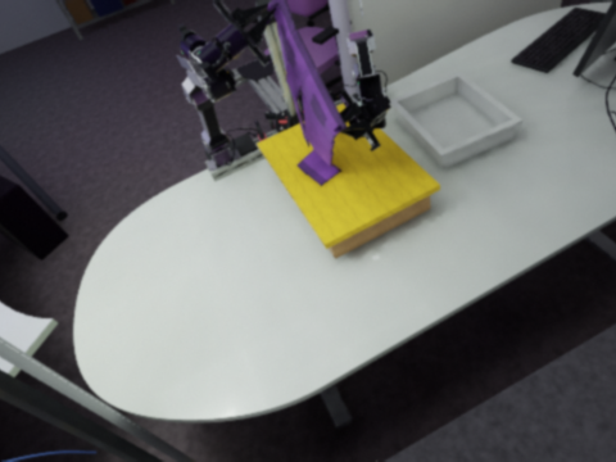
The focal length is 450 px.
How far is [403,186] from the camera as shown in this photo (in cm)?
125.4

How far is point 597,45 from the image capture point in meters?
1.383

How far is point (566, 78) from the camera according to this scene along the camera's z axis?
5.094ft

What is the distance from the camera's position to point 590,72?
1.546 m

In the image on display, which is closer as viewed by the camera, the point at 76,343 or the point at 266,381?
the point at 266,381

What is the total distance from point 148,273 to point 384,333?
2.444ft

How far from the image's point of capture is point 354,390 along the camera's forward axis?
5.820ft

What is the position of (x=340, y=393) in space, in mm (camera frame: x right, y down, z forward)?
(130, 639, 1781)

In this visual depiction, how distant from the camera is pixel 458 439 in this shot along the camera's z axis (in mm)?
1576

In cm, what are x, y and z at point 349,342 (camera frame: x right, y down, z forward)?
(10.2, 27.1, 110.3)

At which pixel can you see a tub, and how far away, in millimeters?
[458, 136], 1479 millimeters

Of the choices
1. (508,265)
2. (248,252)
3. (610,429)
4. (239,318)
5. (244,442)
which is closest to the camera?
(508,265)

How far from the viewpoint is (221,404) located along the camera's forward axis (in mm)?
1076

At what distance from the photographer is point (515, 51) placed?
5.649 ft

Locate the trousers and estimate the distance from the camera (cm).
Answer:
(317, 121), 115.5 cm

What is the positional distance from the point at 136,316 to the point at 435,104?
1.212m

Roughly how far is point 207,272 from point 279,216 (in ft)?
0.915

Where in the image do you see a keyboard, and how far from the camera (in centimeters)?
(573,25), 172.5 centimeters

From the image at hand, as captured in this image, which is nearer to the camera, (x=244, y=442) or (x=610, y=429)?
(x=610, y=429)

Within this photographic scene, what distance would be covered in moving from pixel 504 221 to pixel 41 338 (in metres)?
1.359
